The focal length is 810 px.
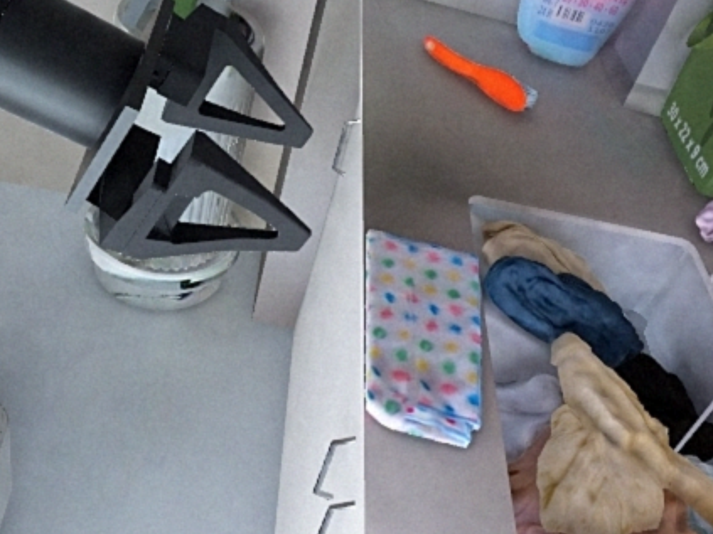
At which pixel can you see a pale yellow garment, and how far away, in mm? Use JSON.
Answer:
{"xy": [602, 450], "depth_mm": 762}

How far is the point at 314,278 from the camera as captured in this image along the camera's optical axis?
167.1 cm

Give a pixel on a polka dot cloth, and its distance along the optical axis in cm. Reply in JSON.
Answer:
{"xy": [415, 393], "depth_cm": 71.0}

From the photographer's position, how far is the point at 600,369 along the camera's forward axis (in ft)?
2.746

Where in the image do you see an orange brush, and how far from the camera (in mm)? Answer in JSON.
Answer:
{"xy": [506, 91], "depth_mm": 1122}

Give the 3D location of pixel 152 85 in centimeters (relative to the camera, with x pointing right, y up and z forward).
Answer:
(-9.3, 8.6, 39.9)

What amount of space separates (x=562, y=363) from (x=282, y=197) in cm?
89.5

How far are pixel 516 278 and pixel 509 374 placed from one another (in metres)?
0.123

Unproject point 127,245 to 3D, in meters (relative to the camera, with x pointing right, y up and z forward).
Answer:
(-0.098, 0.010, 0.378)

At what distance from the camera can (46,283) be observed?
6.049 feet

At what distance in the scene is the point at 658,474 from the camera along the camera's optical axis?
767 millimetres

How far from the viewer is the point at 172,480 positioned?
1572 mm

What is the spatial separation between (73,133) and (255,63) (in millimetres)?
106

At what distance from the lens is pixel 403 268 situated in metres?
0.824

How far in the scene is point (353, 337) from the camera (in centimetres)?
107.0

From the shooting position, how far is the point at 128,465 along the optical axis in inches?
62.08
